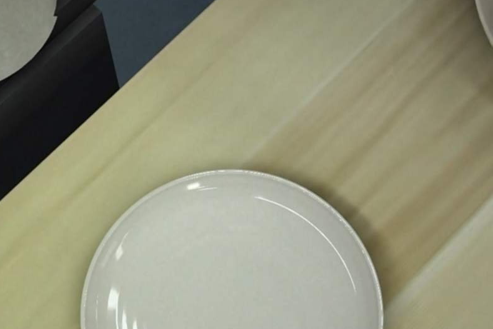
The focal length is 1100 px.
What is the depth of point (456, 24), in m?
0.780
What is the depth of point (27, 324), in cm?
73.0
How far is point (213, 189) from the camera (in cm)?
73.4
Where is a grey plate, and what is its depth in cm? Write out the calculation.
Position in the image: (258, 290)
Opposite edges: (80, 317), (383, 317)
Apparent size = 383 - 80 = 303 px
Physical size: about 19.3 cm
Distance = focal length * physical size / apparent size = 1100 * 19.3 / 303 = 70.1 cm
